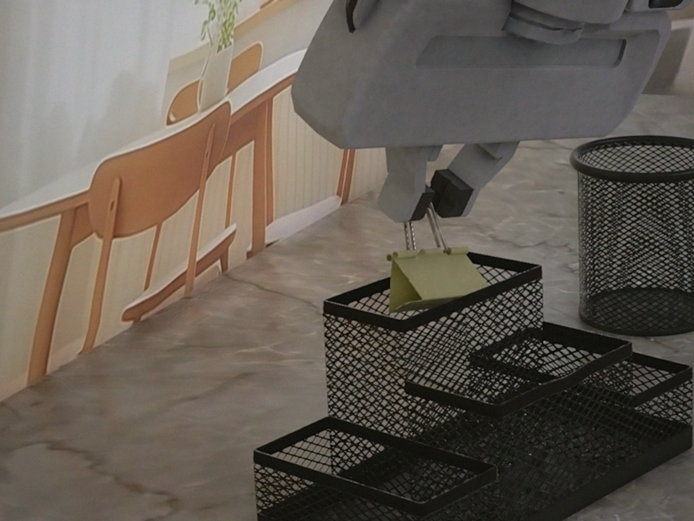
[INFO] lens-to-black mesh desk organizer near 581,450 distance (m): 0.93
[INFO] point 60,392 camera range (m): 1.05
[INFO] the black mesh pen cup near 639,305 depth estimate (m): 1.14
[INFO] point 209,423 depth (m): 0.99
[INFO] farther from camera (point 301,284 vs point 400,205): point 301,284
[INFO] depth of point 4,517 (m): 0.89
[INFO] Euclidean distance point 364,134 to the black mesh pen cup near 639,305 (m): 0.40
